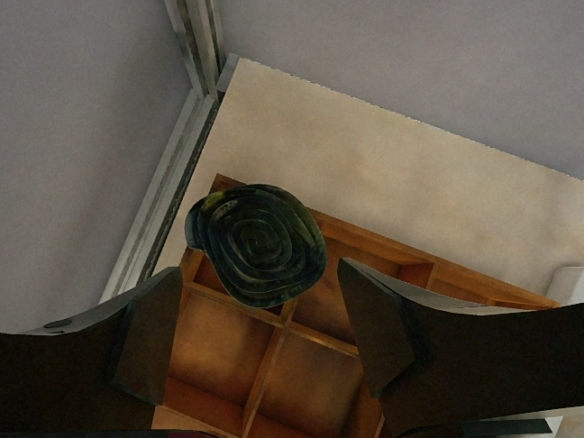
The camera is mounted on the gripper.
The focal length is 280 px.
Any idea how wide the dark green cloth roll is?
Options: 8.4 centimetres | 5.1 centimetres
8.4 centimetres
